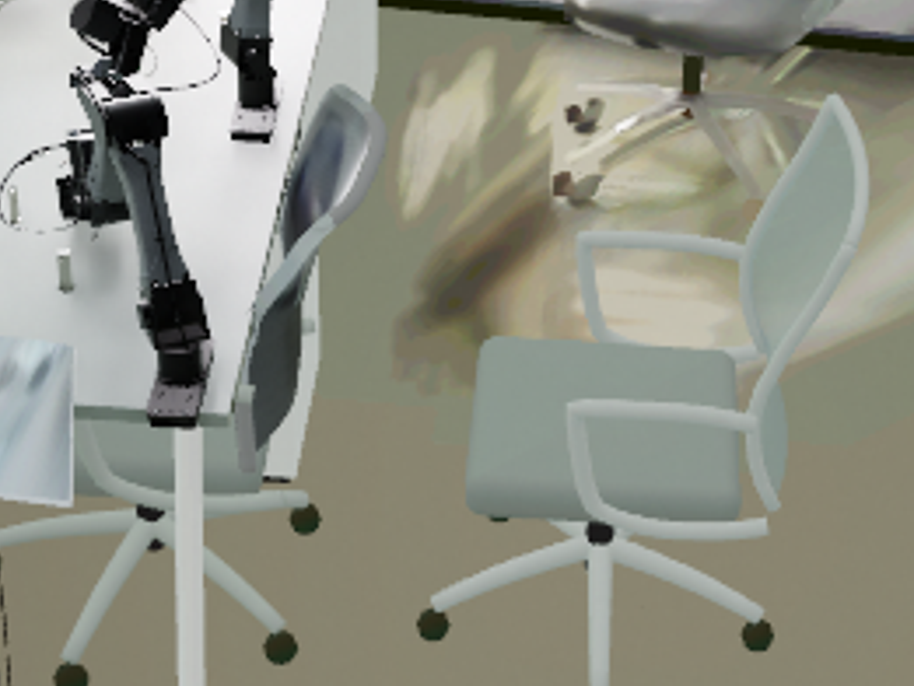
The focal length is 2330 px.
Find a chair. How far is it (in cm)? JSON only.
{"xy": [236, 463], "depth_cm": 372.8}
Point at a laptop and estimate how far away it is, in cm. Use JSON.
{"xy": [22, 453], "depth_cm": 296.5}
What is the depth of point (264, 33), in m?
3.852
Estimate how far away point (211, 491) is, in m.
3.734
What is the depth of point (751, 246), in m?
3.943
